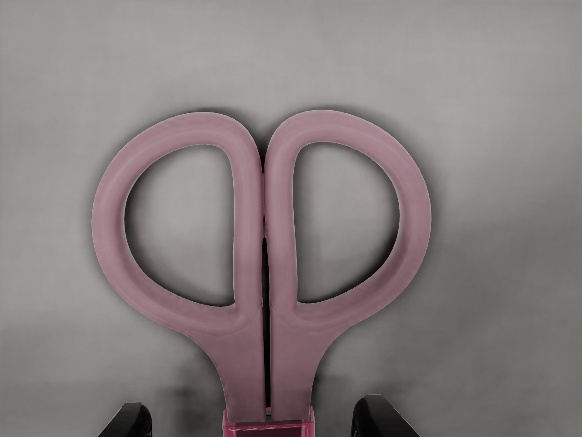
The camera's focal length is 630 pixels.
(1) What depth does the camera see the pink scissors seen at (291, 401) at?
Solution: 0.115 meters
(2) How far from the camera would you say point (207, 62) is?
Solution: 0.103 meters
(3) Check: point (184, 226) nearer than 0.27 meters to camera? Return a boolean.
Solution: true
(4) Distance, point (465, 320) to the pink scissors seen at (291, 401)?
Solution: 0.037 meters
(5) How far away does point (307, 387) sit from the point where this was shot?
Solution: 0.115 meters
(6) Is point (559, 4) more than 0.2 meters from where the picture was taken? Return a boolean.
Solution: false
(7) What depth would a depth sensor at the camera report for point (244, 26)?
Solution: 0.101 meters
